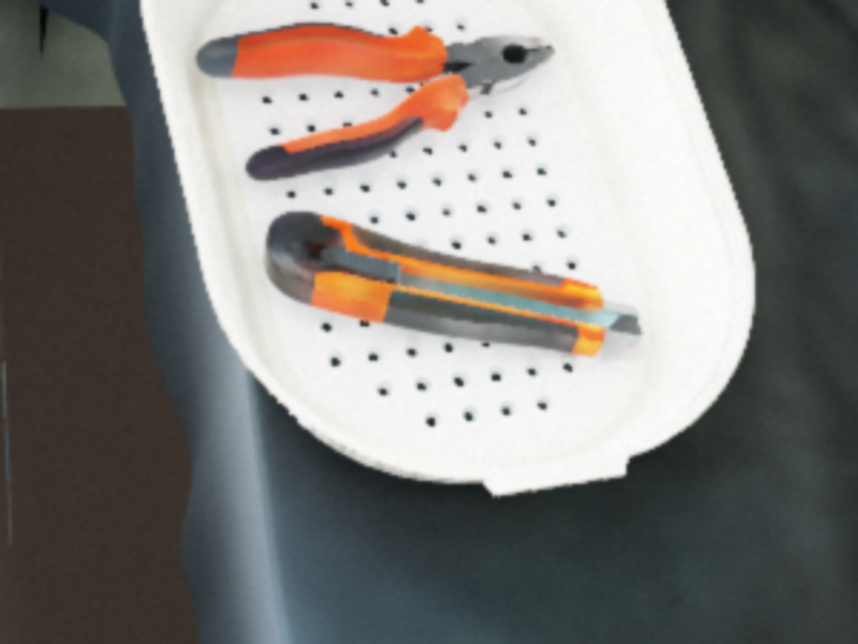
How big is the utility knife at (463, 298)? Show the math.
True size ~ 15.6 cm
Edge pixels: (263, 247), (637, 342)
Size in the image = sqrt((637 - 263)**2 + (342 - 247)**2) = 386 px
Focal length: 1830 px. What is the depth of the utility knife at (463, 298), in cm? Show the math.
Distance from the camera = focal length * true size / size in the image = 1830 * 15.6 / 386 = 74.0 cm
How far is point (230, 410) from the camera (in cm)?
75.4
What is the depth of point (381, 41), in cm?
77.1
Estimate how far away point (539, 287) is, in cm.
74.8
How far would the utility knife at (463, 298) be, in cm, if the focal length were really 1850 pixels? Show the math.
Distance from the camera = focal length * true size / size in the image = 1850 * 15.6 / 386 = 74.8 cm
